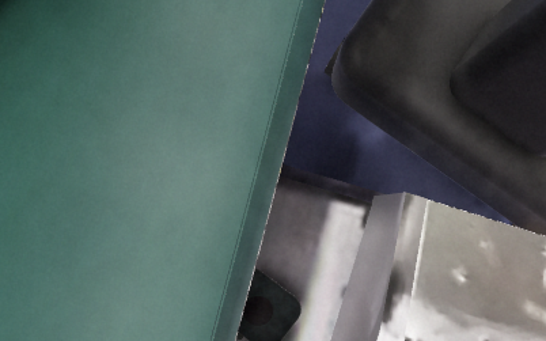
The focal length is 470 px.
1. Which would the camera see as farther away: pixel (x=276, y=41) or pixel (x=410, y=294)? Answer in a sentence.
That's pixel (x=410, y=294).
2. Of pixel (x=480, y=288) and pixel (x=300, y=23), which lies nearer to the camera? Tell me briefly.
Pixel (x=300, y=23), by the look of it.
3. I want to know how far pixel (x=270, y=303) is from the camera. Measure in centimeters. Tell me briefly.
Looks like 28.1 cm.
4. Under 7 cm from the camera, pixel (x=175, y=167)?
No.
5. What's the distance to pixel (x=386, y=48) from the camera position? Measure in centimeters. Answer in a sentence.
The depth is 64.6 cm.
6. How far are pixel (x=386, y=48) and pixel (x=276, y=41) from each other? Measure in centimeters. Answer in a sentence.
My estimate is 52.5 cm.
